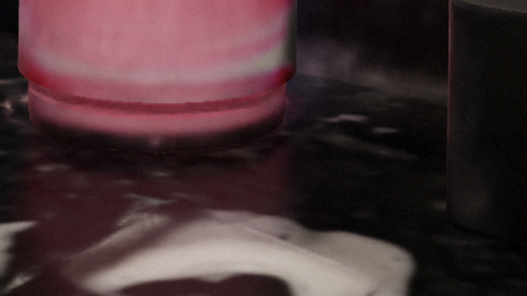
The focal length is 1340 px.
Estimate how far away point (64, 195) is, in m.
0.36
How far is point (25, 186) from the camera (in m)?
0.37
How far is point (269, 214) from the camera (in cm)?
35.7
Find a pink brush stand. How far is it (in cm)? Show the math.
Location: (176, 77)
Opposite edges: (18, 44), (296, 50)
Size in the image = sqrt((296 - 18)^2 + (50 - 44)^2) = 278 px
Real size ≈ 8.5 cm
Depth = focal length * real size / size in the image = 1340 * 8.5 / 278 = 41.0 cm
